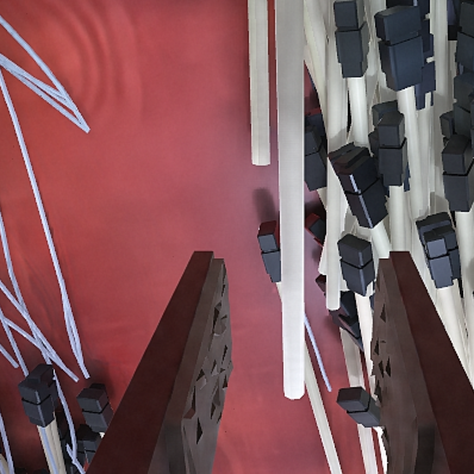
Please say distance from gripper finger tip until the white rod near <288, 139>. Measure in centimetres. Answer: 3.2
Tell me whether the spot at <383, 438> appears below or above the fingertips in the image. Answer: below
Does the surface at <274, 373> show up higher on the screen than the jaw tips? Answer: no
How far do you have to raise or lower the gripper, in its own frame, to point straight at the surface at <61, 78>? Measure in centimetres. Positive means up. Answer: 1.9
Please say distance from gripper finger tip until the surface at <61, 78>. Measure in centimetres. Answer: 14.1
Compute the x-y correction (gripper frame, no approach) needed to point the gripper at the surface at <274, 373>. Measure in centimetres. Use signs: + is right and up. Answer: (-1.3, -11.3)
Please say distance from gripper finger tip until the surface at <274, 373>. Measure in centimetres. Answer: 16.0
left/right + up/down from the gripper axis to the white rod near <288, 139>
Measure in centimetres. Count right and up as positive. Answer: (-0.2, 2.7)
